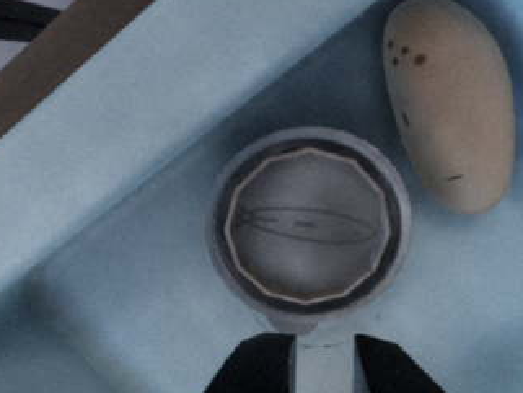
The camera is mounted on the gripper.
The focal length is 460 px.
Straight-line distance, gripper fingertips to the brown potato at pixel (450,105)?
Estimated at 8.3 cm.
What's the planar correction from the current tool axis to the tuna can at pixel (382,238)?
Move the gripper 2.1 cm right and 2.8 cm up.
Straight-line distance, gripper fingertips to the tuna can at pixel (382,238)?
Estimated at 4.8 cm.
